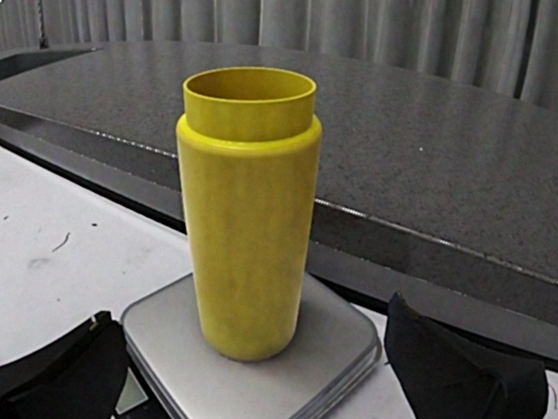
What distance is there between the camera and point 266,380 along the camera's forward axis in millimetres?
197

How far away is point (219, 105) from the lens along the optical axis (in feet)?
0.39

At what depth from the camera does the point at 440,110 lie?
469mm

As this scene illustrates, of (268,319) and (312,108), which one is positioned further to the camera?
(268,319)

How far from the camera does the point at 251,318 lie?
0.585 ft

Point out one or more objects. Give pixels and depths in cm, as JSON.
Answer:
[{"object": "yellow squeeze bottle", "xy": [246, 116], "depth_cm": 12.0}]

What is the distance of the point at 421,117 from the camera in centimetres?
43.2

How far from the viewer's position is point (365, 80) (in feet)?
1.93

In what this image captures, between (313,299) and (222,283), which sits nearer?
(222,283)

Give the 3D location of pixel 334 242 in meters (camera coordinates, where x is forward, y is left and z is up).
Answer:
(0.265, -0.042, -0.025)

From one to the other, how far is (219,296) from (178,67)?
58.5cm

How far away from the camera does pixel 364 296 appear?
32.1 cm

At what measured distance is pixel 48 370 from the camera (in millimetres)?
70

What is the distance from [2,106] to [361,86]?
0.63 metres

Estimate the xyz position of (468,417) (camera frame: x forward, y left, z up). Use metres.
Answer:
(0.067, -0.047, -0.050)

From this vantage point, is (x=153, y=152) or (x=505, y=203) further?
(x=153, y=152)

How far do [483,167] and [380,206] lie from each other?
15.9 centimetres

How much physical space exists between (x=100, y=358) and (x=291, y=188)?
0.09 m
